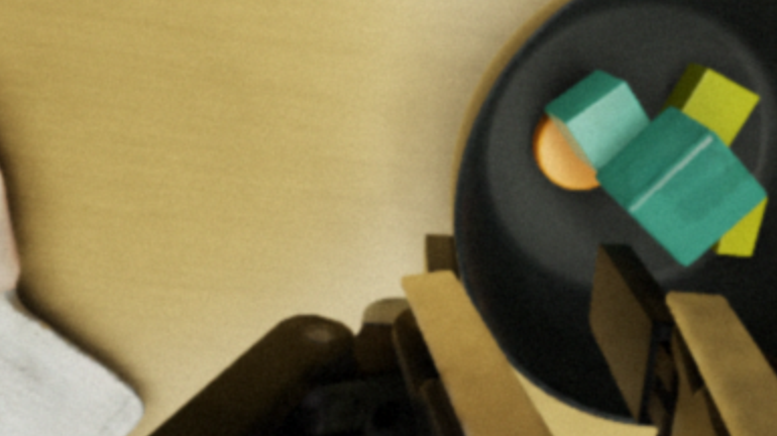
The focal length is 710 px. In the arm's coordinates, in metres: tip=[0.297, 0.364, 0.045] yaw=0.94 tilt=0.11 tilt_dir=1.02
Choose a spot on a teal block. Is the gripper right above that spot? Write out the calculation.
Teal block: at (677, 156)
Where the gripper would land: (458, 169)
Offset right in the image ≈ 0.069 m
Offset up in the image ≈ 0.011 m
Image right, in the arm's axes = (cos(yaw), sin(yaw)) = (cos(0.94), sin(0.94)) = (0.590, 0.808)
Image up, in the arm's axes = (-sin(yaw), cos(yaw)) = (-0.808, 0.590)
Move = offset right × image right + offset up × image up = 0.069 × (0.590, 0.808) + 0.011 × (-0.808, 0.590) = (0.032, 0.062) m
New position = tip + move = (0.297, 0.364) + (0.032, 0.062) = (0.329, 0.426) m
Distance to move = √(0.032² + 0.062²) = 0.070 m
Lined up (within 0.02 m)? 0.070 ≥ 0.02, so no
